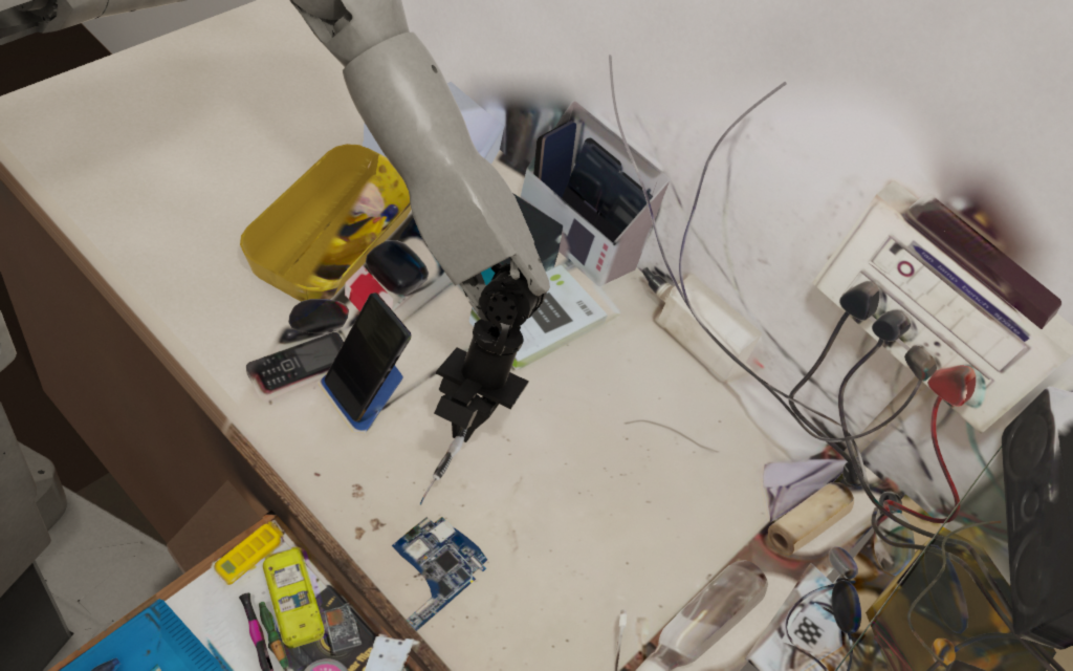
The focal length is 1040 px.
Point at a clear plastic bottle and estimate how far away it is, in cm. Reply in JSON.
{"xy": [720, 596], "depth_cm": 124.6}
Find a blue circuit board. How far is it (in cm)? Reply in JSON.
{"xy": [452, 569], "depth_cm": 126.4}
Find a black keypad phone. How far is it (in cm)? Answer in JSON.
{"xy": [282, 363], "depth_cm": 138.4}
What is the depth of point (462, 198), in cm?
115.8
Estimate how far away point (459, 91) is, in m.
1.713
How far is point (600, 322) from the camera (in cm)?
152.7
